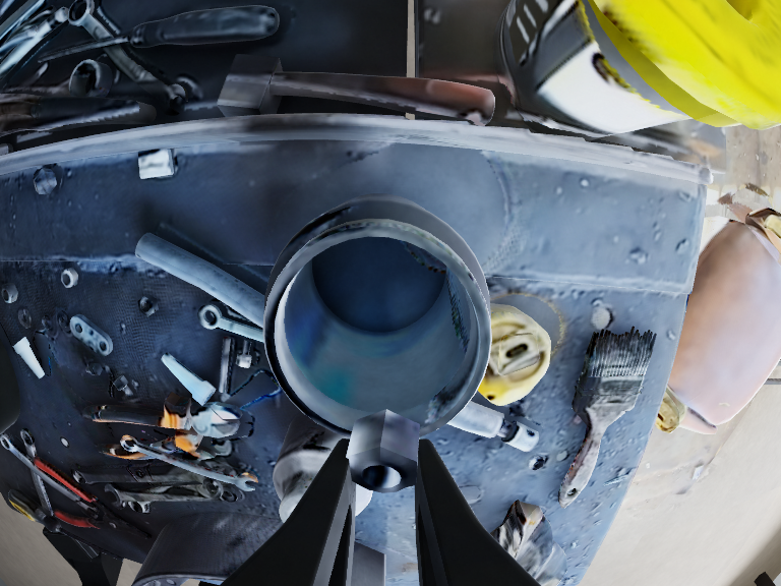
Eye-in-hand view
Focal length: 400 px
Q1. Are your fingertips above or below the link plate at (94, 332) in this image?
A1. Below

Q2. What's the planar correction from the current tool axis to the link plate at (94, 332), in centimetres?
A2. 22.3 cm to the left, then 6.0 cm down

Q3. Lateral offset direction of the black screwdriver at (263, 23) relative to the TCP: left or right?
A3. Left

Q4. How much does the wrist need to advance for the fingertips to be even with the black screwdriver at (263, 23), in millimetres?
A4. About 167 mm

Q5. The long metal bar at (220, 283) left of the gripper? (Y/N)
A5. Y

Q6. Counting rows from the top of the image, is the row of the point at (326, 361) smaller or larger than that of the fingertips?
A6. Smaller

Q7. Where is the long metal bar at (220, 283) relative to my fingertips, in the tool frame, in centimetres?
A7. 9.8 cm to the left, then 1.8 cm down, then 13.4 cm forward

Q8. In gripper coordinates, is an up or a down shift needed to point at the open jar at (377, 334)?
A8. Down

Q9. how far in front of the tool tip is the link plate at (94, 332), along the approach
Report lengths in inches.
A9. About 5.5 in

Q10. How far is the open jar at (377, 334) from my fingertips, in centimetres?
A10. About 14.5 cm

